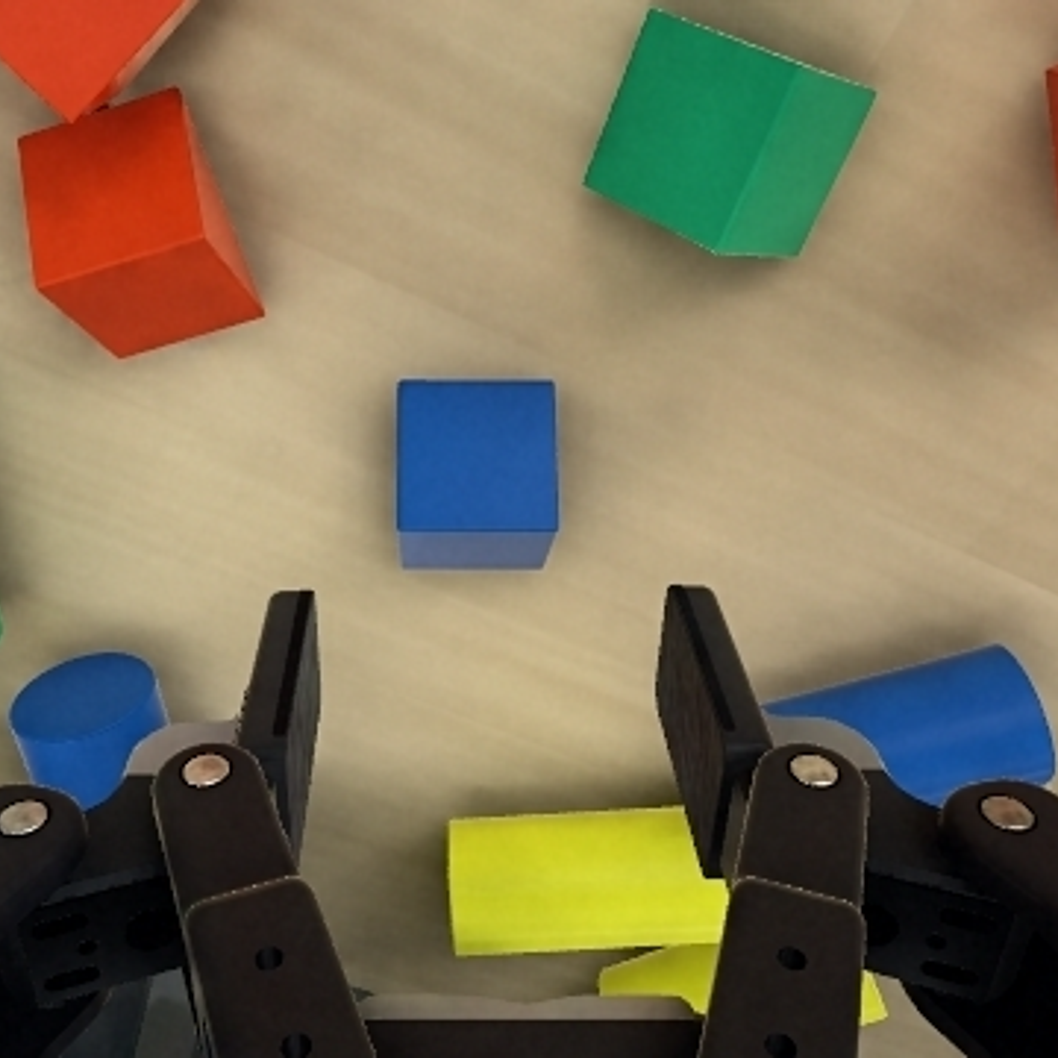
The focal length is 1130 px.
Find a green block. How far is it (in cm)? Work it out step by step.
Pixel: (665, 139)
Endpoints: (614, 102), (831, 185)
Size in pixels = √((831 - 614)² + (185 - 102)²) = 232 px
Physical size ≈ 4.0 cm
Distance = focal length × physical size / size in pixels = 1130 × 4.0 / 232 = 19.5 cm
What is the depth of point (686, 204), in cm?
18.1
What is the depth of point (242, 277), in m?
0.194
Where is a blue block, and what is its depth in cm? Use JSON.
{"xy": [506, 468], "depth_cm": 20.6}
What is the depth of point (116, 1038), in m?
0.249
